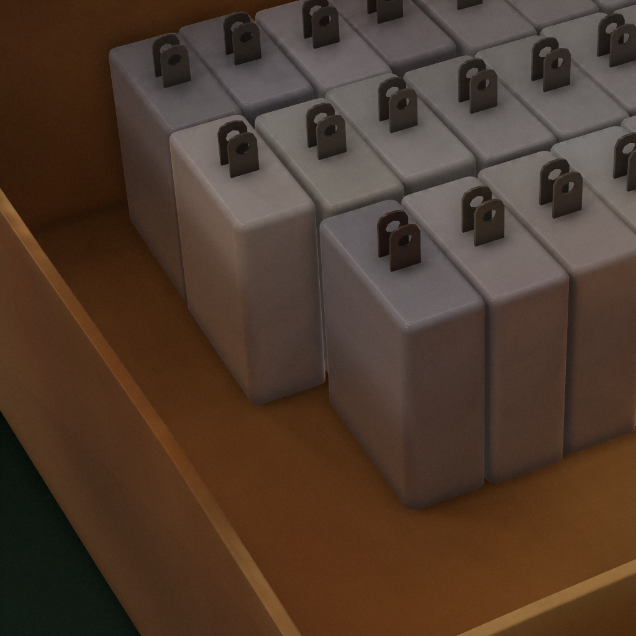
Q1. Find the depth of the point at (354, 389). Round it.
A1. 53 cm.

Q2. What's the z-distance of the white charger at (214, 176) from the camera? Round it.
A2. 54 cm.

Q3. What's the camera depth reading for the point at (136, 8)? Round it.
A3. 60 cm.

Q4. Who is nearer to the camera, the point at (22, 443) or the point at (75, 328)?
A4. The point at (75, 328).

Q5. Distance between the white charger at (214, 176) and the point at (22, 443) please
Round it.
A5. 9 cm.

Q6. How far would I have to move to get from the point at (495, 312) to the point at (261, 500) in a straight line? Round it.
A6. 8 cm.

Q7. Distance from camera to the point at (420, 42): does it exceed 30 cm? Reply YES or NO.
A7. YES.

